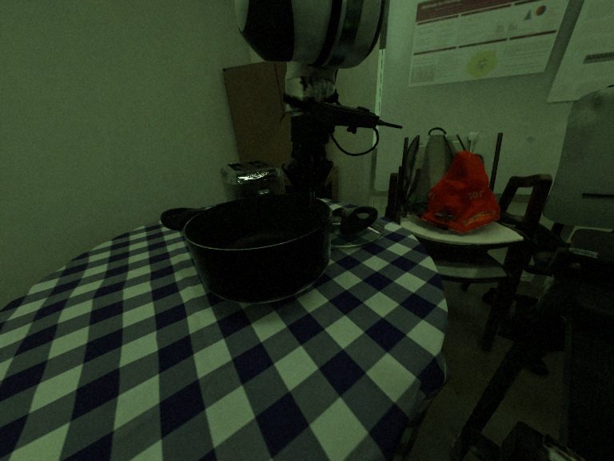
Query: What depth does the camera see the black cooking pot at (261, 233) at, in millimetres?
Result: 512 mm.
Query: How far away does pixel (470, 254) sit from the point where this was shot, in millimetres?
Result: 1083 mm.
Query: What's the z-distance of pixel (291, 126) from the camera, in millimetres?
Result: 388 mm.
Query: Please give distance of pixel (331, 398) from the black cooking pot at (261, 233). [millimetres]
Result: 351 mm.
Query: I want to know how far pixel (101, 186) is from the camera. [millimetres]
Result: 701 mm.
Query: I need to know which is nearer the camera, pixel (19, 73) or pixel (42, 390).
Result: Pixel (42, 390).
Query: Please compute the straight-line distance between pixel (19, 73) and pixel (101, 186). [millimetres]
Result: 301 mm.
